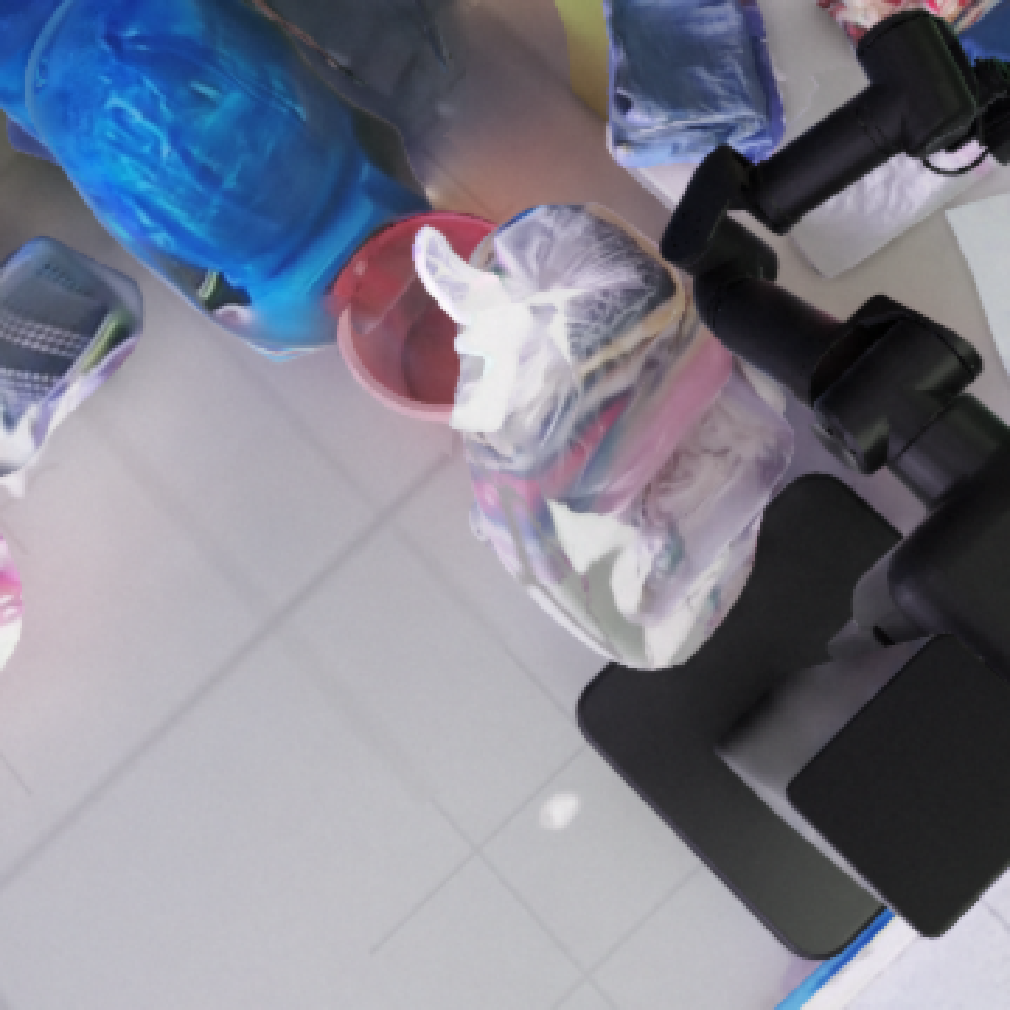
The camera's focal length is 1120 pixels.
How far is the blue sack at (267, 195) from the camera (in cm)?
182.2
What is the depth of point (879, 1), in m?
1.478
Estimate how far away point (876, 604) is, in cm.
100.7
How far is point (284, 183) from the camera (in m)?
1.922
